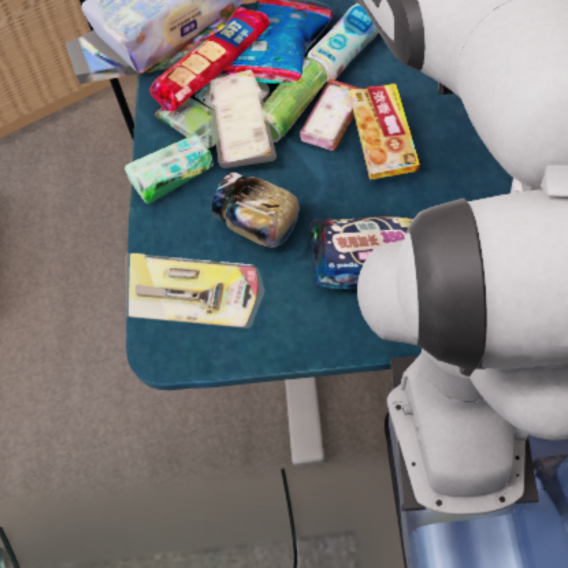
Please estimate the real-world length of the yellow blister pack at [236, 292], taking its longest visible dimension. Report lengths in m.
0.20 metres.
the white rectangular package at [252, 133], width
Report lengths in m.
Around 0.09 metres, I'd say.
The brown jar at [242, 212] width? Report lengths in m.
Somewhere near 0.11 metres.
